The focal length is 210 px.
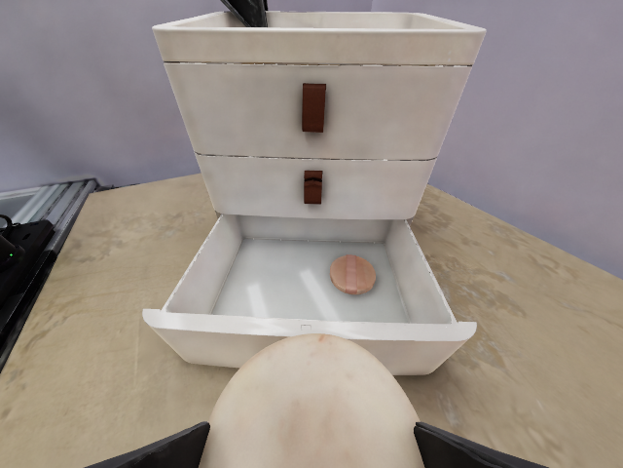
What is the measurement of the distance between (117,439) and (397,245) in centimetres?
33.0

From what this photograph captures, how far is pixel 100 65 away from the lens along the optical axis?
41.3 cm

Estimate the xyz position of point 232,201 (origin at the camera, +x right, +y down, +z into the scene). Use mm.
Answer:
(-97, -40, 261)

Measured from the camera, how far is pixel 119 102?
0.453m

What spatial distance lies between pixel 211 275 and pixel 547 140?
0.539 meters

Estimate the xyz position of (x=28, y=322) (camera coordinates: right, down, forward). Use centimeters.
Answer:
(-32.3, 10.1, 24.4)

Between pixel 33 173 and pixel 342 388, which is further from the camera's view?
pixel 33 173

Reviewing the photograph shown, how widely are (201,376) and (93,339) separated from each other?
133 mm

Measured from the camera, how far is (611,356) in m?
0.220

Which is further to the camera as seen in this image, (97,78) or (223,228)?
(97,78)

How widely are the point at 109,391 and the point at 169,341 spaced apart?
0.282ft

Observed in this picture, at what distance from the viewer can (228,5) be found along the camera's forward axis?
10.39 inches

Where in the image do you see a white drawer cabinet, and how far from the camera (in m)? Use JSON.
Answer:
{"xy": [288, 175], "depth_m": 0.234}

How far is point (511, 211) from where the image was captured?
410 mm

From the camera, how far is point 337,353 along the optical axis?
0.108 m

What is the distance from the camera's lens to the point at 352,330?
0.163 metres

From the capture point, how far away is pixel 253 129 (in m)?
0.206

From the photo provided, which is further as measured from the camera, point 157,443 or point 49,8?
point 49,8

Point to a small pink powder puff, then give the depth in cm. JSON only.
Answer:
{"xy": [356, 281], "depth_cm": 26.8}
